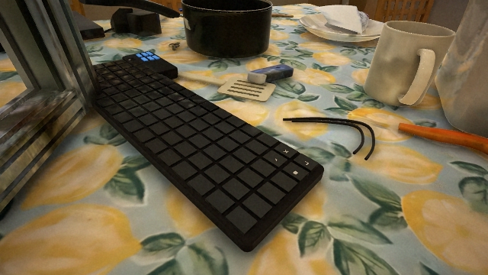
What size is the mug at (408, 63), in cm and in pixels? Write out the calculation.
Real size ≈ 12.5 cm
Endpoints: (395, 105), (421, 23)
Size in pixels = √((421 - 395)² + (105 - 23)²) = 86 px
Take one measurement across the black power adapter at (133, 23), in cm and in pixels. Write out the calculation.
Real size ≈ 5.4 cm
Endpoints: (132, 33), (135, 10)
Size in pixels = √((135 - 132)² + (33 - 10)²) = 23 px
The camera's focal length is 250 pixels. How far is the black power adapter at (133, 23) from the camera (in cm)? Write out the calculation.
Distance = focal length · real size / size in pixels = 250 · 5.4 / 23 = 58.7 cm
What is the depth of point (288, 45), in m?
0.574
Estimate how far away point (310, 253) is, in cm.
18.1
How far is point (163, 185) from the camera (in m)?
0.228
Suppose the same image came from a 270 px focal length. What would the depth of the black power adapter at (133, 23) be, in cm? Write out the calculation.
Distance = focal length · real size / size in pixels = 270 · 5.4 / 23 = 63.4 cm
